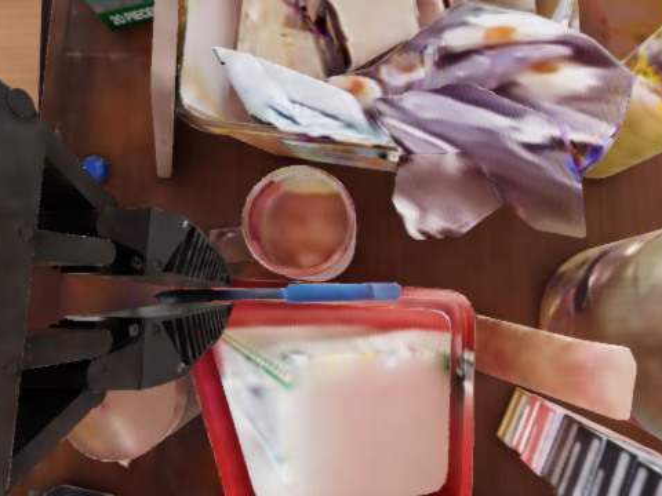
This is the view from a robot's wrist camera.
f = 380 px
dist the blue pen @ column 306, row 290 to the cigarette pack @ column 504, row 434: 9.1 inches.
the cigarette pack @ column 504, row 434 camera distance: 11.6 inches.
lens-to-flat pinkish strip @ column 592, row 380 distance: 5.8 inches.
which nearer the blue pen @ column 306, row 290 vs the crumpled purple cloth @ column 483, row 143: The blue pen.
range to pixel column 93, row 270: 4.7 inches.
